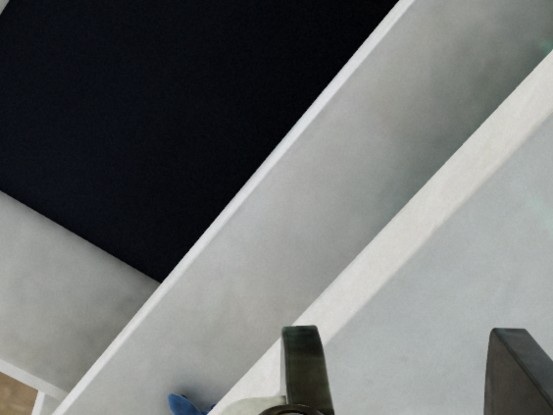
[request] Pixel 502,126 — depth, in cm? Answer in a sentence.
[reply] From the viewpoint of this photo, pixel 502,126 is 31.4 cm away.
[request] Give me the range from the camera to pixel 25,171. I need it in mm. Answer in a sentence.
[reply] Measured from the camera, pixel 25,171 is 810 mm away.
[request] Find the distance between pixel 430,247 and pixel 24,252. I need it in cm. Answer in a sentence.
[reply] The segment joining pixel 430,247 and pixel 24,252 has a length of 54.6 cm.
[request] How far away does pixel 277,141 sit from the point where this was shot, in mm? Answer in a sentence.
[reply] The camera sees pixel 277,141 at a depth of 809 mm.
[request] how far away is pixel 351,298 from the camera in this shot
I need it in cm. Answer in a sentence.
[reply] Pixel 351,298 is at a depth of 33.9 cm.
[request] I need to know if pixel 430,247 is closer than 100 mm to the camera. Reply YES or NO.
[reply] NO.
